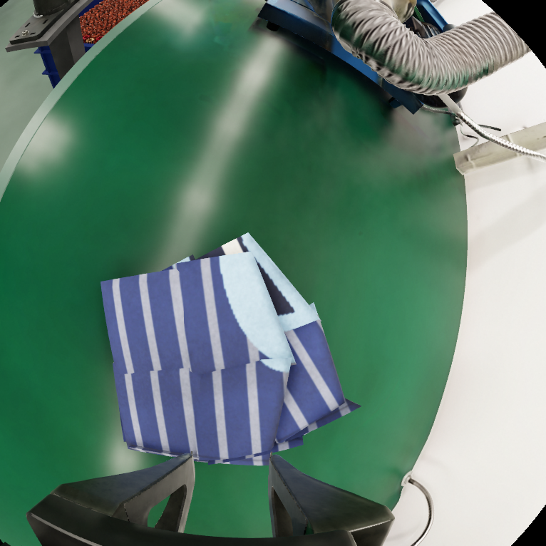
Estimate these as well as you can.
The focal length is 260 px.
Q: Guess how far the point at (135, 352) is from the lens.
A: about 172mm
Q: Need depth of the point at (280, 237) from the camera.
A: about 278mm
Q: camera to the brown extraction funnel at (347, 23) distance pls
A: about 166mm
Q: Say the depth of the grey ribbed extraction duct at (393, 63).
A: about 176mm
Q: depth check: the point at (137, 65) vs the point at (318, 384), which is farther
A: the point at (137, 65)
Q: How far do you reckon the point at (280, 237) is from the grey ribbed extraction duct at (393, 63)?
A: about 229mm
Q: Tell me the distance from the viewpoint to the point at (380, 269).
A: about 340mm
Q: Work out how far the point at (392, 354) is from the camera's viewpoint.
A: about 343mm
